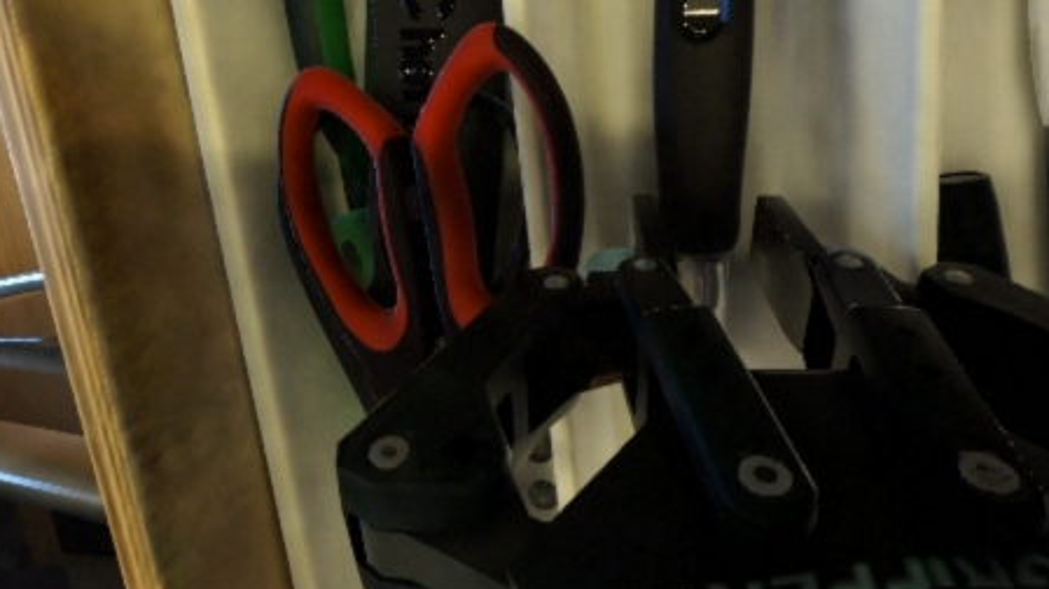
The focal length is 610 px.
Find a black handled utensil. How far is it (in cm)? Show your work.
Location: (690, 115)
Edge pixels: (652, 78), (751, 78)
Size in pixels = 751 − 652 = 99 px
Actual size ≈ 2.7 cm
Depth = focal length × actual size / size in pixels = 610 × 2.7 / 99 = 16.6 cm
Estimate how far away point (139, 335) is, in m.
0.16
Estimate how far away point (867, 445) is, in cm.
8.1
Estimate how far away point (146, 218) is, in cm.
15.9
